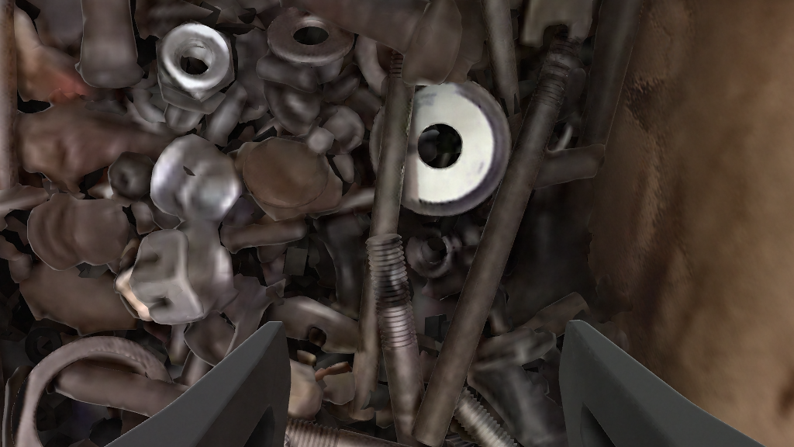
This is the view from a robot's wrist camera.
TCP to the small bright nut at (197, 91) along tool axis: 57 mm
the small bright nut at (197, 91) left/right of gripper: left
Up/down (gripper camera) from the tool axis to the small bright nut at (197, 91): up
forward gap from the fingertips along the gripper's axis to the surface at (541, 206): 93 mm
fingertips to the surface at (603, 42): 102 mm
the surface at (729, 272) above/below tool axis (wrist cam): up: 3 mm
